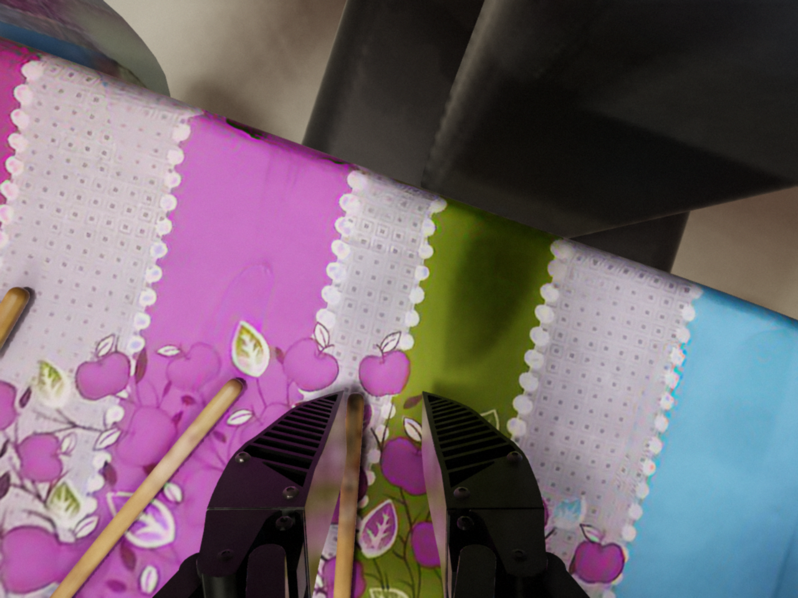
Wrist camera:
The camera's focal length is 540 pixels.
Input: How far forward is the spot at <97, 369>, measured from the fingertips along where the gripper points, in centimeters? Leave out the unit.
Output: 1.6
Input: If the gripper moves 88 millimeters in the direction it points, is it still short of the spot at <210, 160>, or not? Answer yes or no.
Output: no
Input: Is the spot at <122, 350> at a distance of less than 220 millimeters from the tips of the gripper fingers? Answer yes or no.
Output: yes
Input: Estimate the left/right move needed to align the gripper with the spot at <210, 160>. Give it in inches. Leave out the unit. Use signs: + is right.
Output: -2.5
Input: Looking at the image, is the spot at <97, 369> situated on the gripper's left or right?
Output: left
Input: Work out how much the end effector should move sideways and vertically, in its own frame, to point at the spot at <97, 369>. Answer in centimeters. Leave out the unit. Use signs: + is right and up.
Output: -10.4, 1.4
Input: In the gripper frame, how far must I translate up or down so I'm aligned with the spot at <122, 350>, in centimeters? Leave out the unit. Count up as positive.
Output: 2.1
